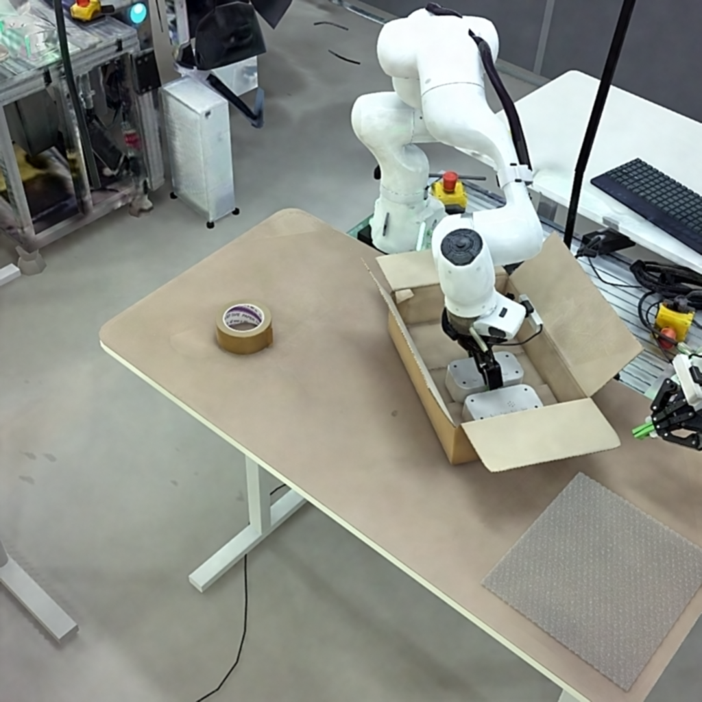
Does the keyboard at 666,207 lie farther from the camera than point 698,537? yes
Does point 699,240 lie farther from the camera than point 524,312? yes
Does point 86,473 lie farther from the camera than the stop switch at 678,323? yes
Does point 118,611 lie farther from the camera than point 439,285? yes
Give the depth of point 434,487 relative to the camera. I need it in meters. 1.54
